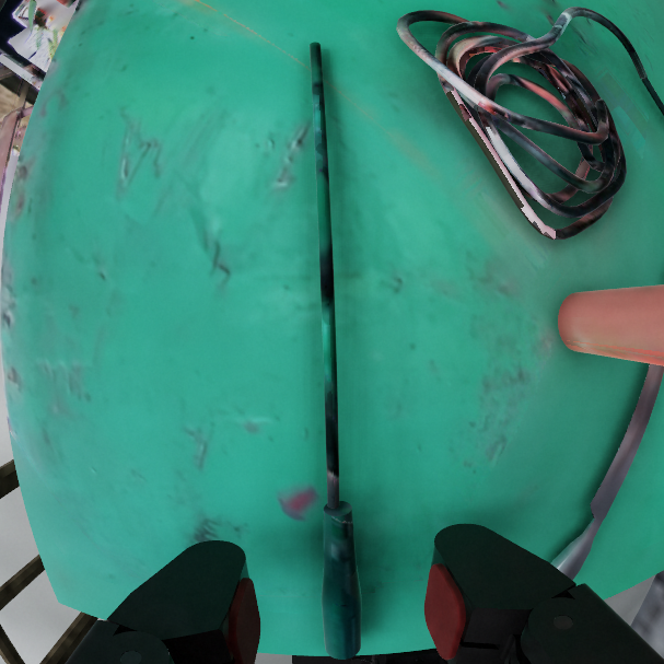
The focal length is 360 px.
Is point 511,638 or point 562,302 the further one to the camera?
point 562,302

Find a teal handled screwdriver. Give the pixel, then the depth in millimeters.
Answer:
[339,619], 117 millimeters

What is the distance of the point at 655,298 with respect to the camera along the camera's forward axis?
8.1 centimetres

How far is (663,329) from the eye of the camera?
2.98 inches

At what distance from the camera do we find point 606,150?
4.75 inches

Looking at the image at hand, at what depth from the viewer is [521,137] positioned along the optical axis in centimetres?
12.0

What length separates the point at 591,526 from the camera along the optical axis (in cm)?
13.6

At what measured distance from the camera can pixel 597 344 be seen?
0.372ft

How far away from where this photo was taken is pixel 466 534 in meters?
0.114

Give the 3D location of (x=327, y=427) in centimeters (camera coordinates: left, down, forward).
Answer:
(0.1, 3.3, 12.0)

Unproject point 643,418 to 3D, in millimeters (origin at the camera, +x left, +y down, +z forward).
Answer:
(-169, 43, 136)

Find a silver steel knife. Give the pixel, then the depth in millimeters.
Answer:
(603, 504), 137 millimeters

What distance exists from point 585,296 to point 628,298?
28mm

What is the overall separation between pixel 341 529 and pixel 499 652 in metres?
0.073

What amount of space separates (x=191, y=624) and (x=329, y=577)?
63 mm

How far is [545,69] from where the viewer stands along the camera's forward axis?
0.130 metres

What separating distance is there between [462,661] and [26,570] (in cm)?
86.6

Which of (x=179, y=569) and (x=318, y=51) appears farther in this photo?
(x=318, y=51)

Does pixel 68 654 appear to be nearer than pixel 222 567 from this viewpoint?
No
